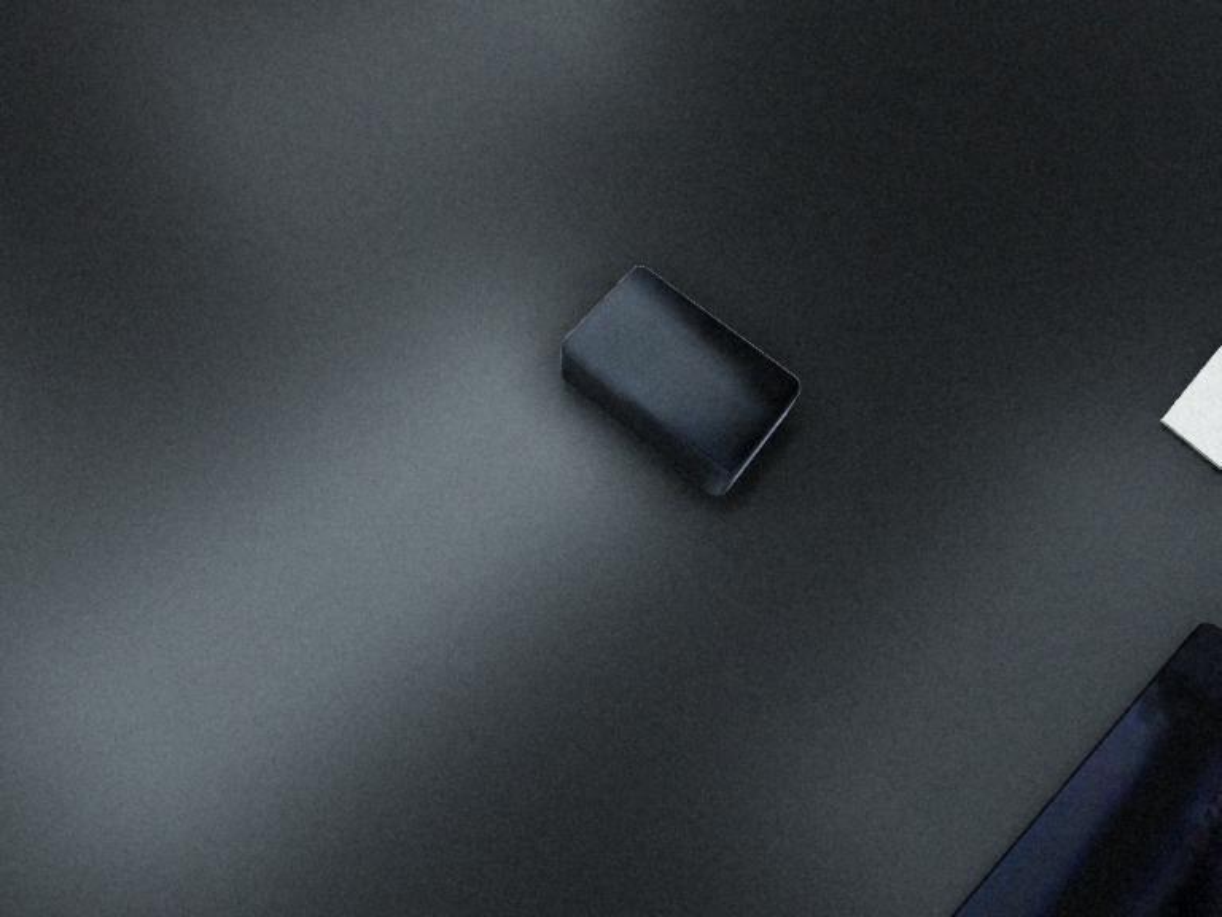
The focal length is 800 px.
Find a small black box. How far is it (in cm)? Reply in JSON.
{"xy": [675, 363], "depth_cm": 17.2}
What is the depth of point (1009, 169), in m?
0.229
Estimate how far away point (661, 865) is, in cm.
14.9
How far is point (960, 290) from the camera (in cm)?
21.0
